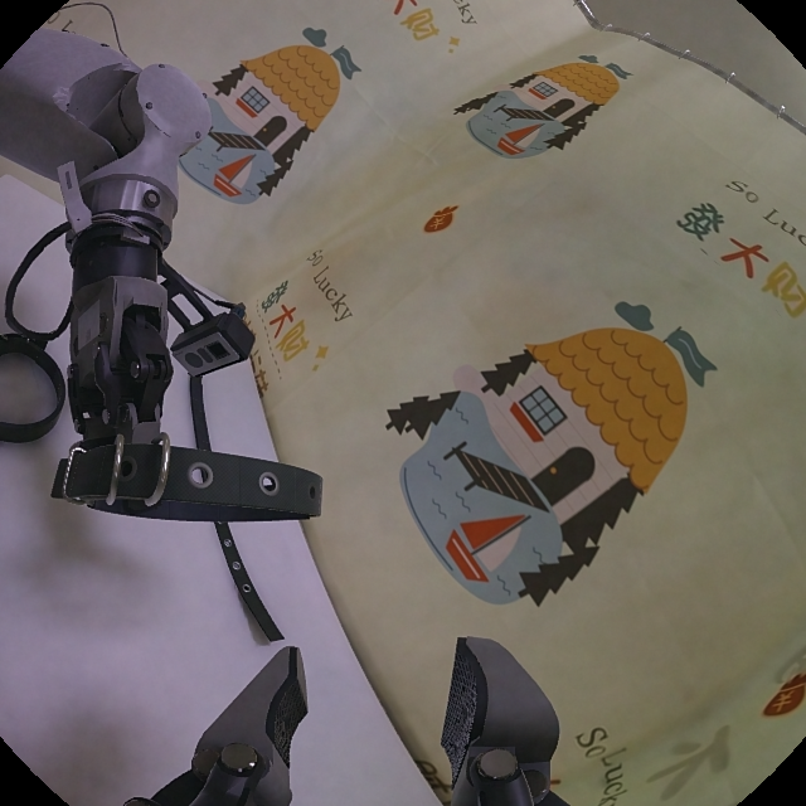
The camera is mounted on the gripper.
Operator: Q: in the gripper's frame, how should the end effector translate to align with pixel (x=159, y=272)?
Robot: 0.160m left, 0.149m up
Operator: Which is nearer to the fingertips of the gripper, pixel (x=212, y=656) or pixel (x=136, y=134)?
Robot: pixel (x=212, y=656)
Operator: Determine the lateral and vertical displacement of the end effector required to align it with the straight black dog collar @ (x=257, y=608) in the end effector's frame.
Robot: 0.134m left, 0.156m down
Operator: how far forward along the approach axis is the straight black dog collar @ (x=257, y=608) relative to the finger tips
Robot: roughly 0.167m
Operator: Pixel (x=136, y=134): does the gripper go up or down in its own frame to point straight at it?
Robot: up
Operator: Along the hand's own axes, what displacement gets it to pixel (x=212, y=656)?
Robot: 0.158m left, 0.162m down, 0.100m forward
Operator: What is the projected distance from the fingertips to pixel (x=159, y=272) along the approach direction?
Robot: roughly 0.132m
